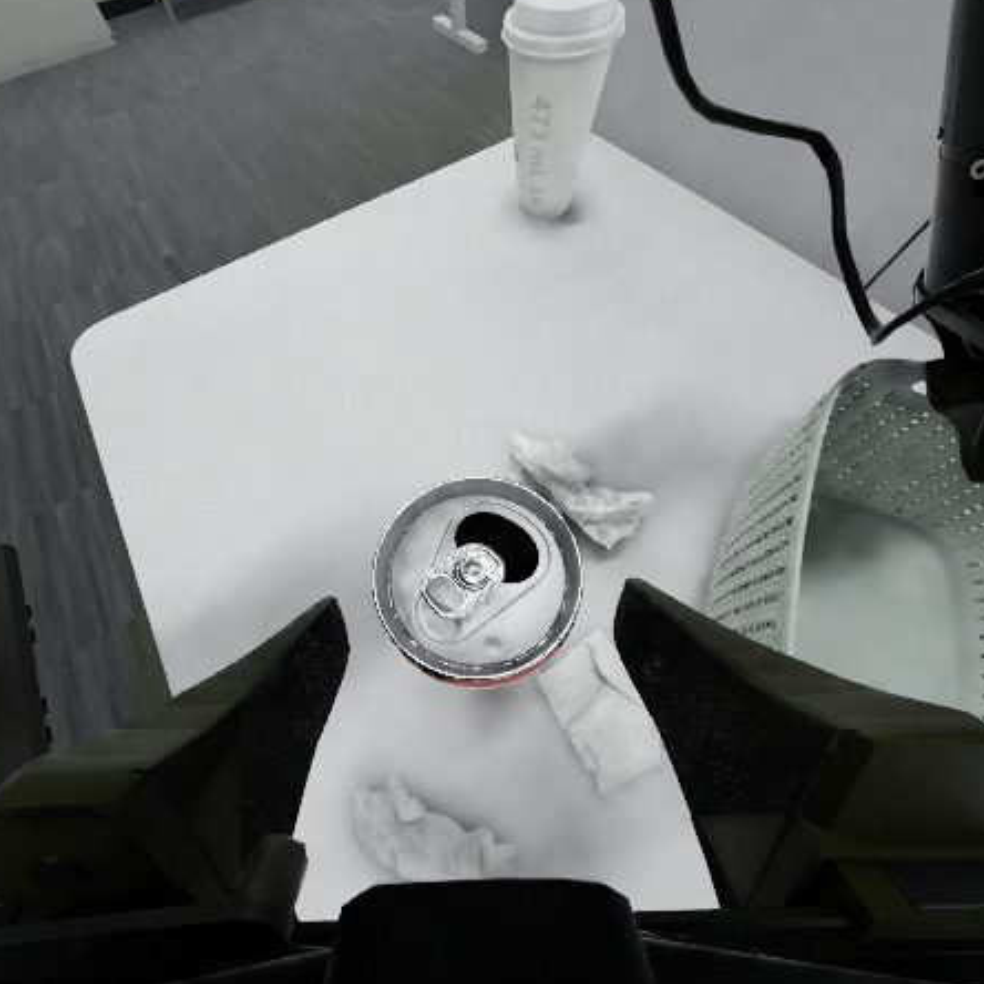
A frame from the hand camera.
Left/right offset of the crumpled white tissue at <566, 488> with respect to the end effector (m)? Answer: Right by 0.062 m.
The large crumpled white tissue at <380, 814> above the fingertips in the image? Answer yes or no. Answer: No.
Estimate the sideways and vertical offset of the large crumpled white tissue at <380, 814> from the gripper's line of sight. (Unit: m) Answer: Left by 0.046 m, then down by 0.131 m.
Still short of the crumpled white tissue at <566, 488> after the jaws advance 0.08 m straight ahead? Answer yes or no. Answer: Yes.
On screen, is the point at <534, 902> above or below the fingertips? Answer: Below.
